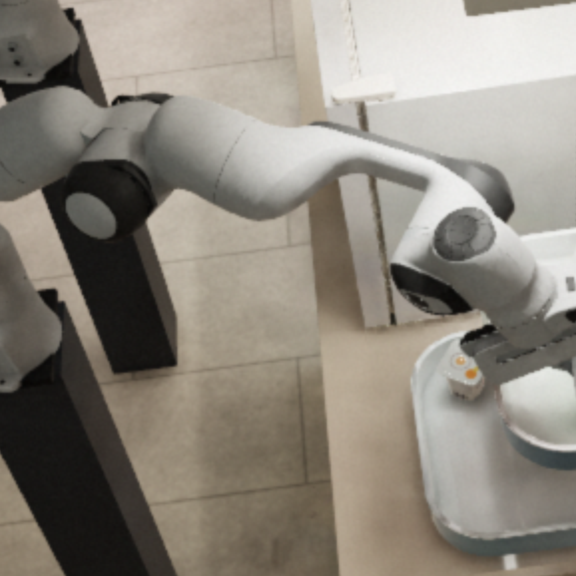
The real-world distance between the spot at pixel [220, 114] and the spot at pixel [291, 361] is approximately 1.63 metres.
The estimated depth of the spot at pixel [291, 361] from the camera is 3.34 metres.
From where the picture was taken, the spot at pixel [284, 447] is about 3.20 metres away.
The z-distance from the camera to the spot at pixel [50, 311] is 2.30 metres.
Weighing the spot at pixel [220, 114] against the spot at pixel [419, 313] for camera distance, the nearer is the spot at pixel [220, 114].
